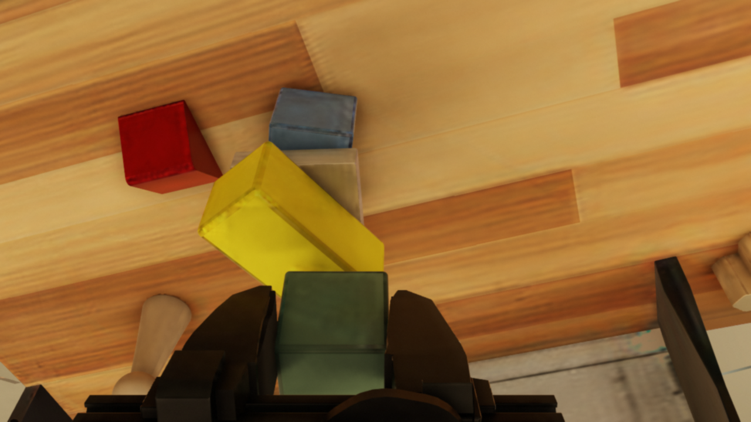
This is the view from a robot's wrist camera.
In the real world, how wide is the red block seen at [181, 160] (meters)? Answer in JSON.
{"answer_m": 0.032}
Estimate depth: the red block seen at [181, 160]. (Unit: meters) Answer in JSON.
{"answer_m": 0.257}
